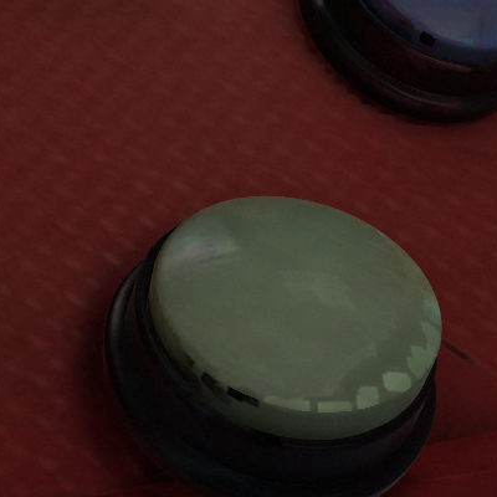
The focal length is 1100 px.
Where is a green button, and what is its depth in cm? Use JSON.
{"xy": [215, 379], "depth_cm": 24.4}
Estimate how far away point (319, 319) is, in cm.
25.3
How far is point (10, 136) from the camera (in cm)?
31.4
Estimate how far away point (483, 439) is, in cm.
31.3
